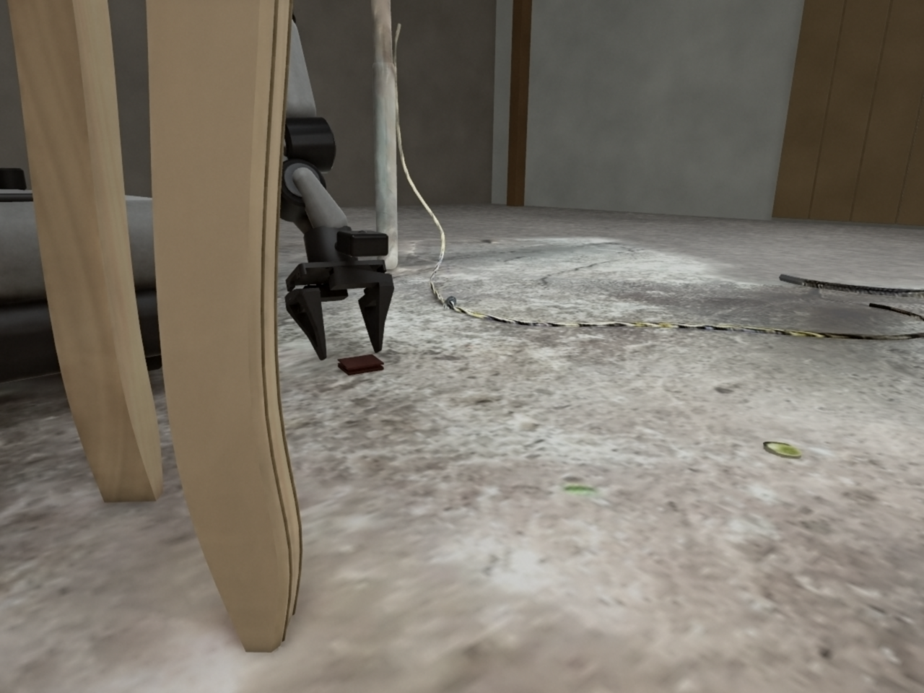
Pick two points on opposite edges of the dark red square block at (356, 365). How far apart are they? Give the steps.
True size ≈ 5.1 cm
Endpoints: (338, 368), (381, 361)
Size in the image = sqrt((381 - 338)^2 + (368 - 361)^2) = 44 px
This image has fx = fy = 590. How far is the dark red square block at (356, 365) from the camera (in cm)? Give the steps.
Distance from the camera = focal length * true size / size in the image = 590 * 5.1 / 44 = 68.4 cm
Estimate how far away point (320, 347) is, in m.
0.649
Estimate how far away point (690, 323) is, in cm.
90.0
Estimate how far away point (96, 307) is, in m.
0.353
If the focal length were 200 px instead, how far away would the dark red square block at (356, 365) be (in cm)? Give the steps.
Distance from the camera = focal length * true size / size in the image = 200 * 5.1 / 44 = 23.2 cm
